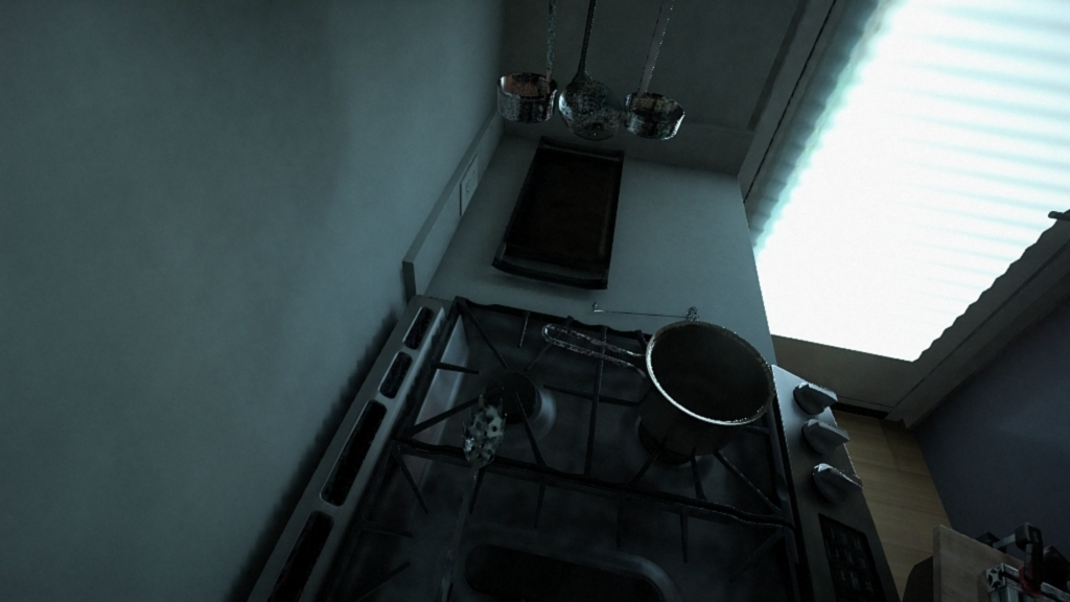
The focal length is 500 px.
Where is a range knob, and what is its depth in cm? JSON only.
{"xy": [837, 484], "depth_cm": 67.3}
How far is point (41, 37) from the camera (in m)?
0.241
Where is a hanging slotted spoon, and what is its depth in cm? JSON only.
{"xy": [585, 80], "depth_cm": 56.7}
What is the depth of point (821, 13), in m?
1.074
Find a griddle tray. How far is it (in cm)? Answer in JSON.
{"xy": [576, 217], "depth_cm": 107.0}
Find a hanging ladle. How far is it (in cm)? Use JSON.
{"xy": [528, 97], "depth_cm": 53.6}
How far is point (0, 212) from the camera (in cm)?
23.9
